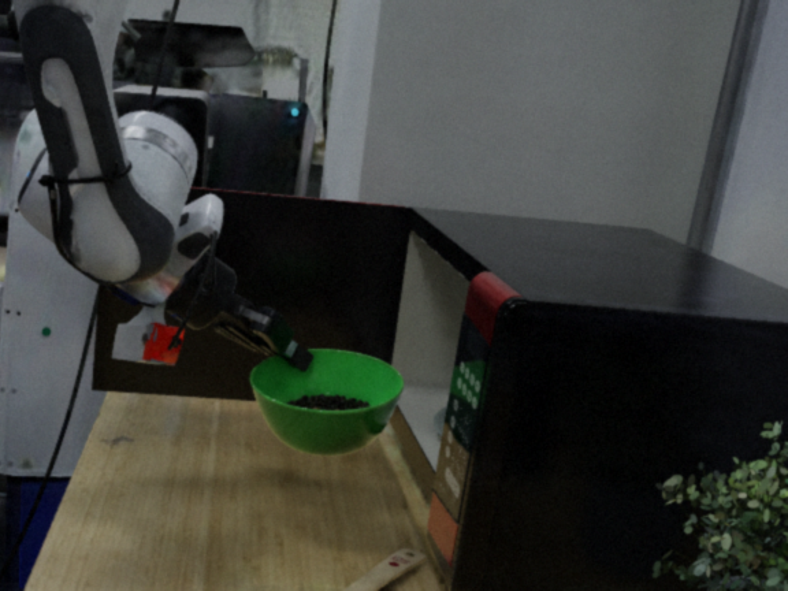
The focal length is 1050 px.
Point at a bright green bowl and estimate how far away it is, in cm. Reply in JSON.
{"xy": [285, 396], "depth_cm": 113.6}
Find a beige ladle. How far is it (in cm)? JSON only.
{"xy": [411, 560], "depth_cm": 100.5}
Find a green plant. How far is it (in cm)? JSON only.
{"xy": [731, 553], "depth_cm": 73.1}
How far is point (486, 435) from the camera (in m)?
0.88
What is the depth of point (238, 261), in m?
1.30
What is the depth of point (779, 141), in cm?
128.2
